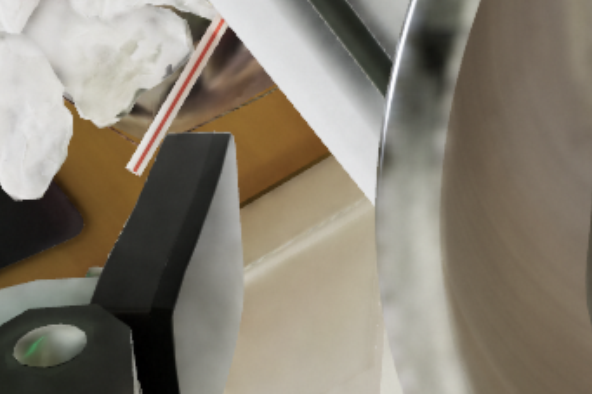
the straw side relative to gripper (left/right): Left
TCP to the crumpled tissue at (65, 42) along tool axis: 38.5 centimetres
axial distance tip to the straw: 35.7 centimetres
gripper advance to level with the spot at (177, 92): 37.5 centimetres
horizontal and vertical gripper correction for the spot at (450, 292): Right: 0.6 centimetres and down: 2.7 centimetres
forward distance from the gripper tips along the approach axis to the spot at (450, 292): 2.4 centimetres
sideways offset of the crumpled tissue at (65, 42) from fingertips: Left: 15.6 centimetres
gripper lateral delta to the spot at (177, 92): Left: 10.3 centimetres
